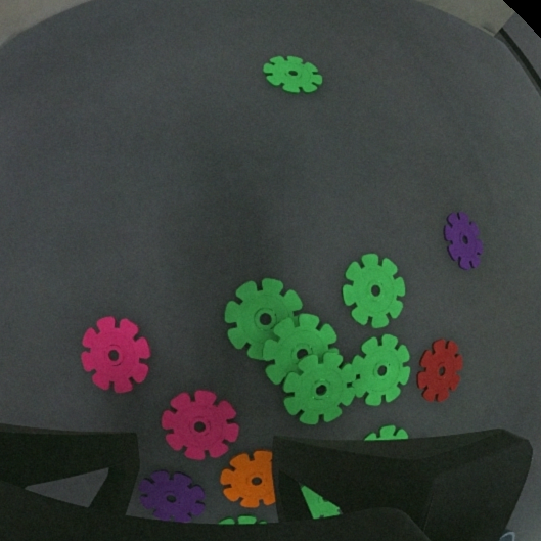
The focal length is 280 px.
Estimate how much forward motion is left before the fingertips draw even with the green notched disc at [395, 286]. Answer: approx. 22 mm
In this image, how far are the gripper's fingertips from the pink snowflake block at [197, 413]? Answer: approx. 23 mm
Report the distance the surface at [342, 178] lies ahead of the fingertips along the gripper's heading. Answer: approx. 24 mm
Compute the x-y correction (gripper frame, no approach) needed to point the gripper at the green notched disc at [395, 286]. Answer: 82 mm right, 60 mm up
